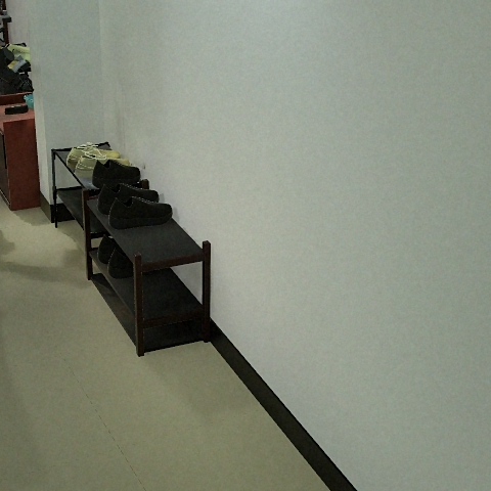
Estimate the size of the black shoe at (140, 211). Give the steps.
True size: about 24.8 cm
Opposite edges: (109, 214), (172, 210)
Apparent size = sqrt((172 - 109)^2 + (214 - 210)^2) = 63 px
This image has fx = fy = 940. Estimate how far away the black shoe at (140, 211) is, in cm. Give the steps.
Distance = focal length * true size / apparent size = 940 * 24.8 / 63 = 370.0 cm
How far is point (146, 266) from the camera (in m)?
3.30
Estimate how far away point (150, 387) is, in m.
3.26
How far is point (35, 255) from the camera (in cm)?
422.1
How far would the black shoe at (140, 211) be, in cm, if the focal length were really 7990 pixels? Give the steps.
Distance = focal length * true size / apparent size = 7990 * 24.8 / 63 = 3145.3 cm
